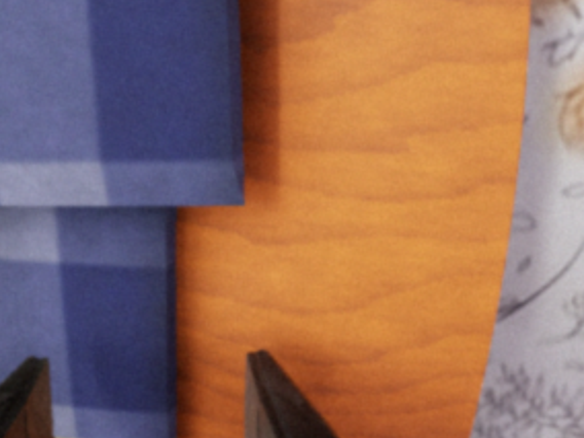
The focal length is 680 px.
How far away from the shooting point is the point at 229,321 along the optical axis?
0.097m

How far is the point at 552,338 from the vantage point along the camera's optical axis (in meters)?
0.165

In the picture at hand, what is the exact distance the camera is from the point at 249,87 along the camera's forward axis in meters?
0.083

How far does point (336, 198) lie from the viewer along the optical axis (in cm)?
8.6

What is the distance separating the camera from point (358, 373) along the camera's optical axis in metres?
0.095

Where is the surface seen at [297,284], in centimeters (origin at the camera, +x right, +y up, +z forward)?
(0.1, -0.9, 9.2)

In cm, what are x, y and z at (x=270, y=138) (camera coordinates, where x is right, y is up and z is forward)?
(-0.3, 1.0, 8.5)

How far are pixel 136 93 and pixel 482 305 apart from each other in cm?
5.1

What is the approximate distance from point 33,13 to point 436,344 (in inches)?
2.59

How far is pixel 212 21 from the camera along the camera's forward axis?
69 millimetres

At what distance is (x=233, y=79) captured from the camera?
0.235 feet

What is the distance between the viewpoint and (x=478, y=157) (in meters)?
0.079

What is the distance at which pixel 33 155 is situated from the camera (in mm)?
73

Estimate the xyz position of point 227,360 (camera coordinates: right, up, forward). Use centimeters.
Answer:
(-0.9, -2.1, 10.0)
